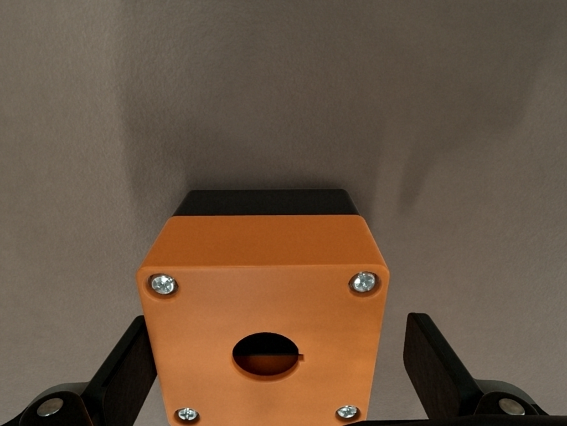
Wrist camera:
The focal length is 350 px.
I'd like the distance from the camera to point 179,332. Round it.

~11 cm

How far back from the lens is point 5,374? Round it.

~21 cm

Can you tell how far point 157,274 is from the camera? Round it.

~10 cm

